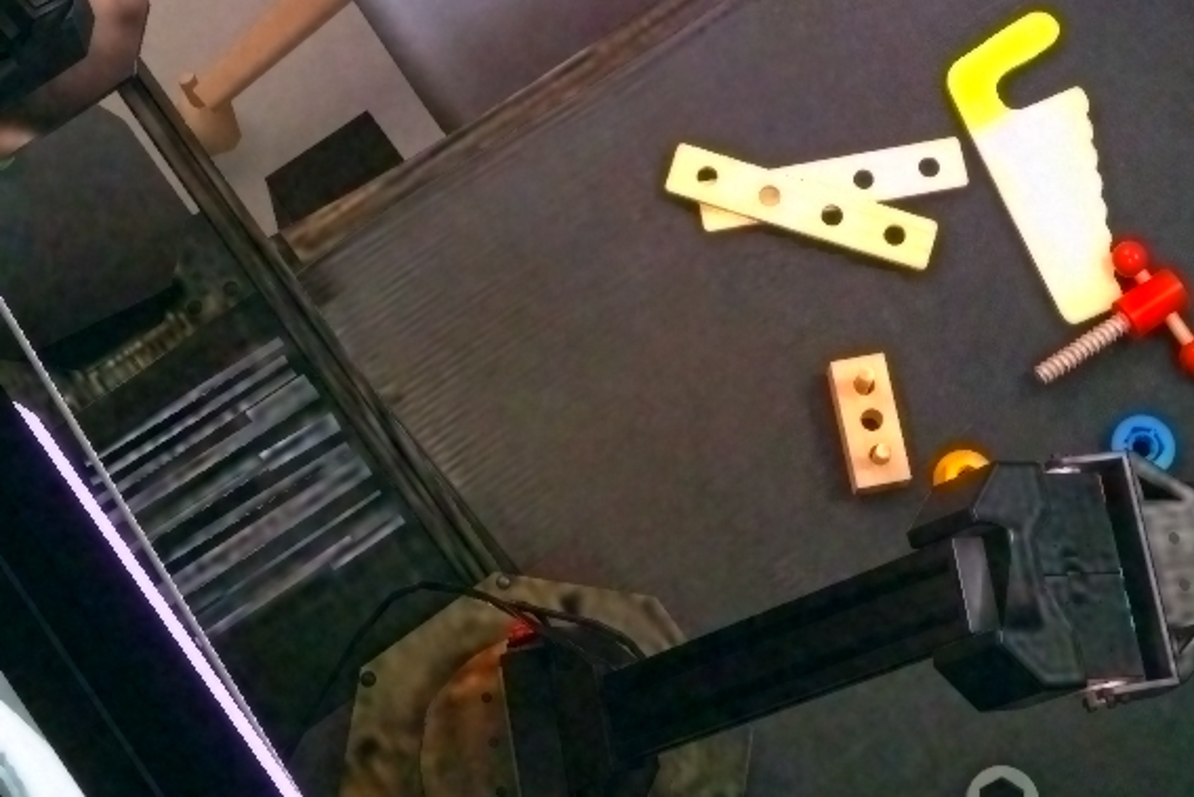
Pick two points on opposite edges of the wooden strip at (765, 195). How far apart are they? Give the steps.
Actual size ≈ 15.0 cm
Edge pixels: (670, 166), (930, 247)
Apparent size = √((930 − 670)² + (247 − 166)²) = 272 px
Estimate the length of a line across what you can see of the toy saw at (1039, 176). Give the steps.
Actual size ≈ 6.1 cm
Edge pixels: (999, 197), (1094, 149)
Apparent size = √((1094 − 999)² + (197 − 149)²) = 106 px
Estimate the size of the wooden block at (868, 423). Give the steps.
Actual size ≈ 7.3 cm
Edge pixels: (854, 357), (882, 489)
Apparent size = √((882 − 854)² + (489 − 357)²) = 135 px
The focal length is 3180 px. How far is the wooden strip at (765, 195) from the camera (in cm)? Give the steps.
Depth = focal length × actual size ÷ apparent size = 3180 × 15.0 ÷ 272 = 175.4 cm
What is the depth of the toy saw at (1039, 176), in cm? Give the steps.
Depth = focal length × actual size ÷ apparent size = 3180 × 6.1 ÷ 106 = 183.0 cm
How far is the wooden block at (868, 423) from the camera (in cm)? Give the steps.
Depth = focal length × actual size ÷ apparent size = 3180 × 7.3 ÷ 135 = 172.0 cm
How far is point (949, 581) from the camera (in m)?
1.288
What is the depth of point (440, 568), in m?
1.692
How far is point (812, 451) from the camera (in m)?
1.721
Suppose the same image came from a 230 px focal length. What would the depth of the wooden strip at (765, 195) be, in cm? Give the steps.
Depth = focal length × actual size ÷ apparent size = 230 × 15.0 ÷ 272 = 12.7 cm
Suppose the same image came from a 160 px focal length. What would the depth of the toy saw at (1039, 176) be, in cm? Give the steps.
Depth = focal length × actual size ÷ apparent size = 160 × 6.1 ÷ 106 = 9.2 cm
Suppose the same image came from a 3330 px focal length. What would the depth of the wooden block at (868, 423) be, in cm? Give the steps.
Depth = focal length × actual size ÷ apparent size = 3330 × 7.3 ÷ 135 = 180.1 cm
